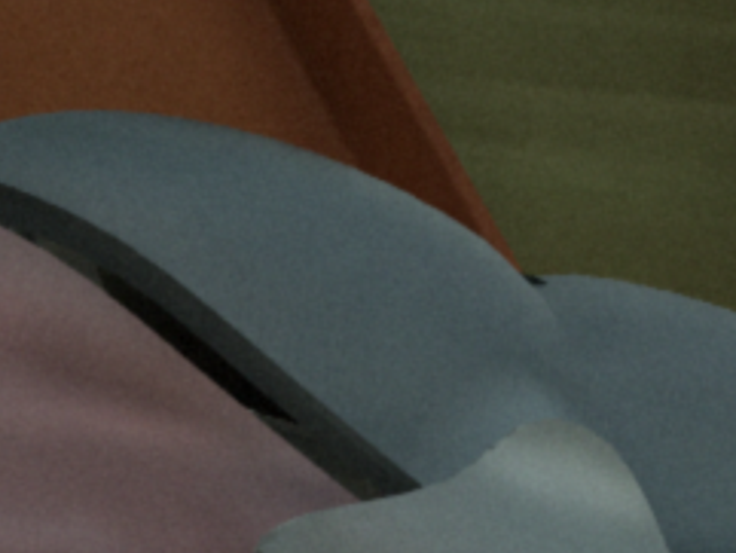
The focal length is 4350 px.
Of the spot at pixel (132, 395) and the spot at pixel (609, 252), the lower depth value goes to the spot at pixel (132, 395).
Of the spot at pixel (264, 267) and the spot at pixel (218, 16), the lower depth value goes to the spot at pixel (264, 267).
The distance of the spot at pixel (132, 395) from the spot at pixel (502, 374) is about 0.035 meters.
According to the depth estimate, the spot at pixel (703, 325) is 0.374 meters from the camera.
